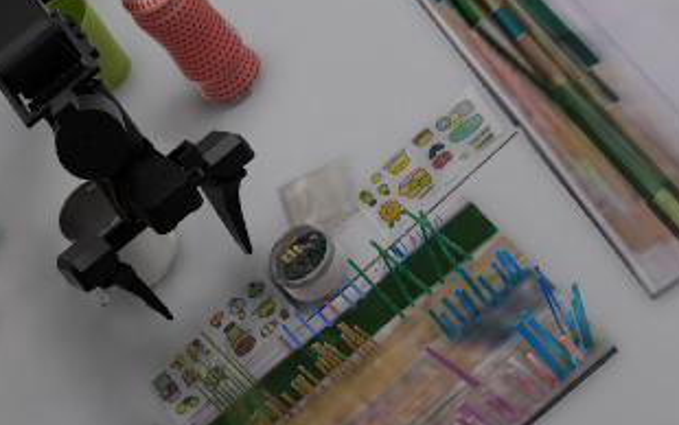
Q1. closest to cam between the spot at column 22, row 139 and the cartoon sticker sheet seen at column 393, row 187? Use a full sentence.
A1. Comparing the spot at column 22, row 139 and the cartoon sticker sheet seen at column 393, row 187, the smaller distance from the camera belongs to the cartoon sticker sheet seen at column 393, row 187.

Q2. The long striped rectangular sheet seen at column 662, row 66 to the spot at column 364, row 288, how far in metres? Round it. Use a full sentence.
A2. The distance separating the long striped rectangular sheet seen at column 662, row 66 and the spot at column 364, row 288 is roughly 0.3m.

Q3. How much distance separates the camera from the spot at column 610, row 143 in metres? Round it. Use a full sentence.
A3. The spot at column 610, row 143 sits 1.5m from the camera.

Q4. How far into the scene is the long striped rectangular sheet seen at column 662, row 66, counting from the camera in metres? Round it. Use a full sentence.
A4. The long striped rectangular sheet seen at column 662, row 66 appears at a camera distance of 1.5m.

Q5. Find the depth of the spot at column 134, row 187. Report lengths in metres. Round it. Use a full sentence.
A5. The estimated depth of the spot at column 134, row 187 from the camera is 1.5m.

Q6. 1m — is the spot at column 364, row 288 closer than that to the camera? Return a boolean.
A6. false

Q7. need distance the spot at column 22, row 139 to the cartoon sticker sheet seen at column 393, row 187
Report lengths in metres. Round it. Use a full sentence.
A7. The vector from the spot at column 22, row 139 to the cartoon sticker sheet seen at column 393, row 187 has a length of 0.5m.

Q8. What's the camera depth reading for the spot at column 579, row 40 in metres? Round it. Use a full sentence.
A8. The spot at column 579, row 40 appears at a camera distance of 1.6m.

